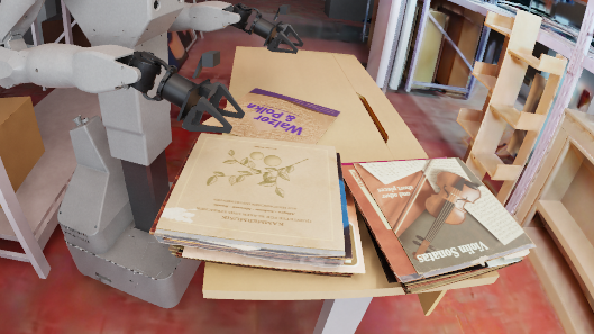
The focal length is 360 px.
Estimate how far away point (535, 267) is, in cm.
152.0
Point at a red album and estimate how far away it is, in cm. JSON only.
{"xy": [375, 222], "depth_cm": 62.8}
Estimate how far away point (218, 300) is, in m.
1.35
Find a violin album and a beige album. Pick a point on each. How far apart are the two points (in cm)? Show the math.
Violin album: pixel (429, 214), depth ≈ 64.8 cm
Beige album: pixel (297, 202), depth ≈ 64.1 cm
Difference across the image ≈ 26.6 cm
Depth difference = 64.8 - 64.1 = 0.7 cm
Distance = √(difference across the image² + depth difference²) = √(26.6² + 0.7²) = 26.6 cm
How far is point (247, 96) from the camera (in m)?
1.16
